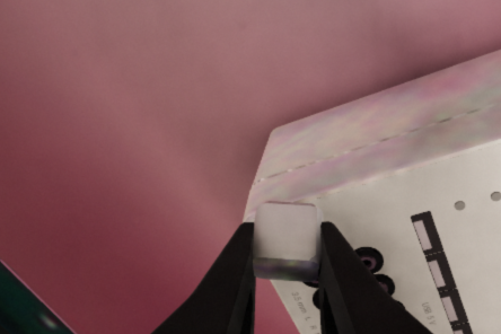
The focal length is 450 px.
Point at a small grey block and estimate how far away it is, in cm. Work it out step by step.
Position in the image: (288, 245)
Edges: (286, 280), (288, 202)
Span in the image = sqrt((288 - 286)**2 + (280 - 202)**2) = 78 px
Real span ~ 1.8 cm
Distance = focal length * real span / span in the image = 450 * 1.8 / 78 = 10.4 cm
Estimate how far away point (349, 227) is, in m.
0.145
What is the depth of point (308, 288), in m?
0.158
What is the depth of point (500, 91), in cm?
15.0
